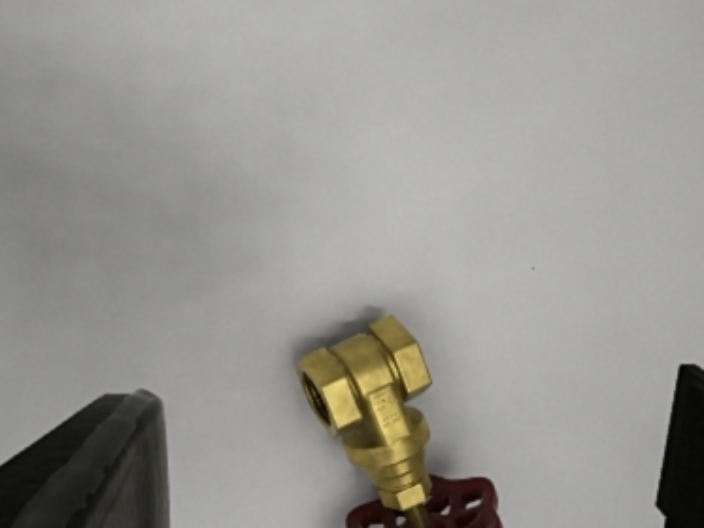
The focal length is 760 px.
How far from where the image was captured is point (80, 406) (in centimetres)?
20.1

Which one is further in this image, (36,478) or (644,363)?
(644,363)

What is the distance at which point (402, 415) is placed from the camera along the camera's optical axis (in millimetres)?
214

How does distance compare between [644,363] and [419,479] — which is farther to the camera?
[644,363]

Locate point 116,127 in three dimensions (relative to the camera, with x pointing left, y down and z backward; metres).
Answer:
(0.059, -0.034, -0.185)

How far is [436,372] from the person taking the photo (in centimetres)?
25.2

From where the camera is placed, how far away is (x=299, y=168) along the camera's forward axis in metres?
0.21

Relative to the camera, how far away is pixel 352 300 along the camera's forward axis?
0.753 ft

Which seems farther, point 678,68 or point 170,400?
point 678,68

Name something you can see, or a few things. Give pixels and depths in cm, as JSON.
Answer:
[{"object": "brass gate valve", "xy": [357, 398], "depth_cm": 21.2}]

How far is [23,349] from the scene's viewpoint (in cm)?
19.0

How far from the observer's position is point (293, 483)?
240 millimetres

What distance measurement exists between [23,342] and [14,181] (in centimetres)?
4.2

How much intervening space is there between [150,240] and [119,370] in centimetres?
3.8

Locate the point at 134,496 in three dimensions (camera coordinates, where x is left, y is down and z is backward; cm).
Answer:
(1.8, 1.9, -6.1)

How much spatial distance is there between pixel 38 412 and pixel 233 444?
0.06 meters

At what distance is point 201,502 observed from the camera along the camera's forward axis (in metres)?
0.23

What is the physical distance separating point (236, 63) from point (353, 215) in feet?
0.18
